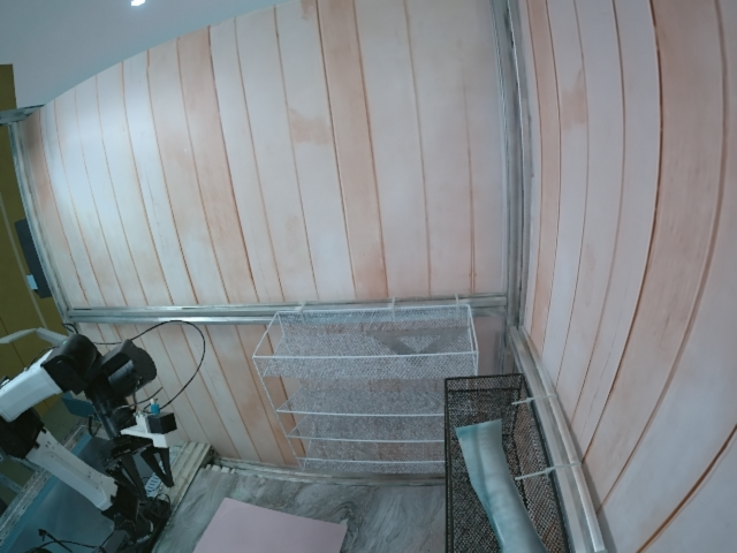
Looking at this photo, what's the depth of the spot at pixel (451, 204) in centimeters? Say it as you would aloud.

Fifty-four centimetres.

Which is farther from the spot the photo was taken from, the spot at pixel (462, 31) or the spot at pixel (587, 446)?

The spot at pixel (462, 31).

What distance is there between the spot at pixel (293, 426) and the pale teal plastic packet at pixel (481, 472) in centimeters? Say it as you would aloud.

Fifty-five centimetres.

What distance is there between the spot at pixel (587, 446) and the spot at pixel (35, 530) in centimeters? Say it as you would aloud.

One hundred twenty-four centimetres.

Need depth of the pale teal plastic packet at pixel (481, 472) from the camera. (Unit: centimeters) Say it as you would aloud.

Thirty-six centimetres.

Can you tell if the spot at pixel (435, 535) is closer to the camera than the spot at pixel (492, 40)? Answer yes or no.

No.

